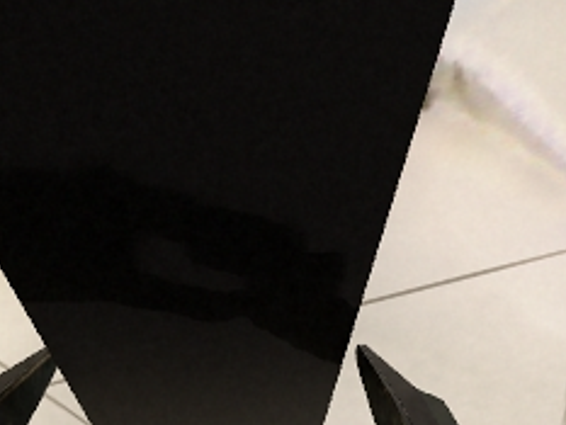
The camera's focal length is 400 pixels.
**Question:** How far is the surface at (x=168, y=338) from me, looking through this camera? Round it.
**Answer:** 12 cm or so.

**Question:** How far is the surface at (x=251, y=355) from me, looking through this camera? Round it.
**Answer:** 13 cm or so.

**Question:** How far is the surface at (x=270, y=105) from me, looking through this camera? Round it.
**Answer:** 8 cm or so.

**Question:** How far is the surface at (x=40, y=394) from me, looking through this camera? Round it.
**Answer:** 12 cm or so.

**Question:** How far is the surface at (x=336, y=103) from me, looking through this camera? Round it.
**Answer:** 8 cm or so.

**Question:** How far is the surface at (x=129, y=132) from me, looking through this camera? Round it.
**Answer:** 8 cm or so.

